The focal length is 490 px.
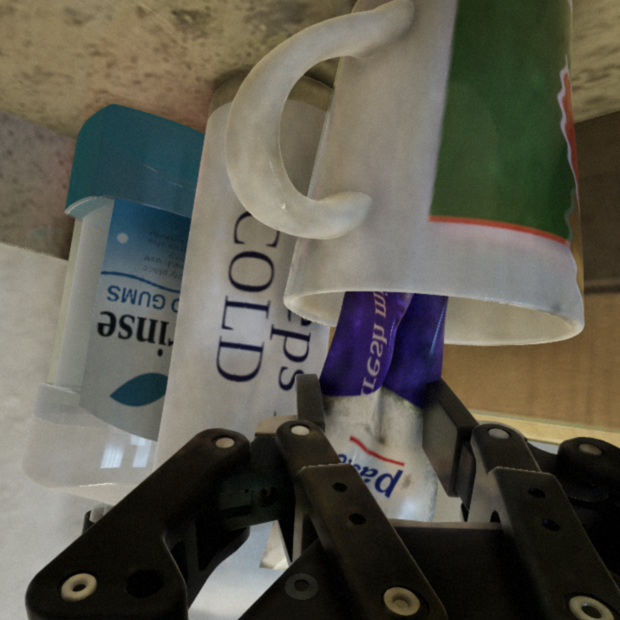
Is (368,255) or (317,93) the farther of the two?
(317,93)

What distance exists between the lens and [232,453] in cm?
11.0

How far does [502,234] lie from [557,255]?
0.057 ft

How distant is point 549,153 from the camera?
0.14 metres

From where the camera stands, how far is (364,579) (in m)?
0.07

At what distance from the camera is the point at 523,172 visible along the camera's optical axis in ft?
0.44

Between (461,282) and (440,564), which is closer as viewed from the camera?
(440,564)

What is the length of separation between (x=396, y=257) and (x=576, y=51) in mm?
129

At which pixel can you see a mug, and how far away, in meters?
[427, 153], 0.134 meters

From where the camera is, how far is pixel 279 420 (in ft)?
0.45

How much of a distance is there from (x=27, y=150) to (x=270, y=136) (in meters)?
0.24

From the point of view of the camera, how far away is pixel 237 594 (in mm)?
184

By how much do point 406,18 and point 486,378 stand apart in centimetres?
15.9

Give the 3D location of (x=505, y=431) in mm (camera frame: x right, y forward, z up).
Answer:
(48, 126, -30)

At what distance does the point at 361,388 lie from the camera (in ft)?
0.51

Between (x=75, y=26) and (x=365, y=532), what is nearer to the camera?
(x=365, y=532)

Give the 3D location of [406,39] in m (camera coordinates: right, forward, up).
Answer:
(0.027, 0.147, 0.077)

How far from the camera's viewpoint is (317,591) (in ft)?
0.25
